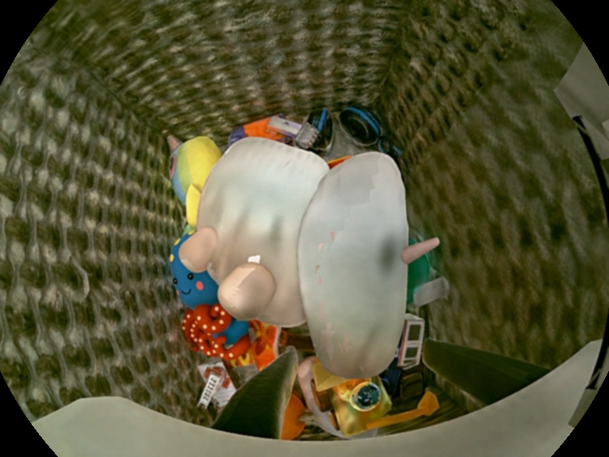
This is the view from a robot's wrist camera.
The end-effector-frame vertical offset from the gripper line to the yellow-orange toy located at (x=350, y=414) comes out to 3.5 in down.
The end-effector-frame vertical offset from the gripper line to the white plush toy located at (x=349, y=258) comes out to 2.6 in up.
The end-effector-frame vertical offset from the gripper line to the point at (x=188, y=382) comes out to 3.9 in down.
The end-effector-frame vertical offset from the gripper line to the point at (x=450, y=219) comes out to 4.2 in up.
The end-effector-frame vertical offset from the gripper line to the point at (x=330, y=278) comes out to 2.1 in up.
The arm's lateral step to align the jaws with the white plush toy located at (x=349, y=258) is 0.4 in left.
To be in line with the point at (x=450, y=219), the fingertips should slide 4.5 in right.
